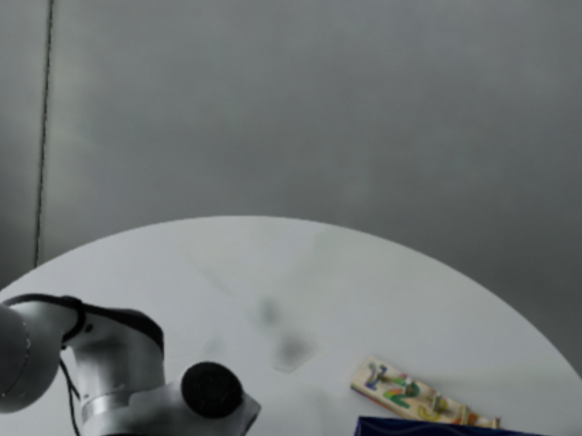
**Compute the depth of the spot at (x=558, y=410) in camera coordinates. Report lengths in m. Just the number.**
4.78

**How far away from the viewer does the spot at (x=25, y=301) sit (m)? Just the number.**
4.20

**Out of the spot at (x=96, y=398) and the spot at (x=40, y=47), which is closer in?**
spot at (x=96, y=398)

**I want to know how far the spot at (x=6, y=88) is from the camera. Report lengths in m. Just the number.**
5.41

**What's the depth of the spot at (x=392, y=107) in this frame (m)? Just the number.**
5.09

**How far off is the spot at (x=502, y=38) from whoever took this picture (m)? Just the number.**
4.90

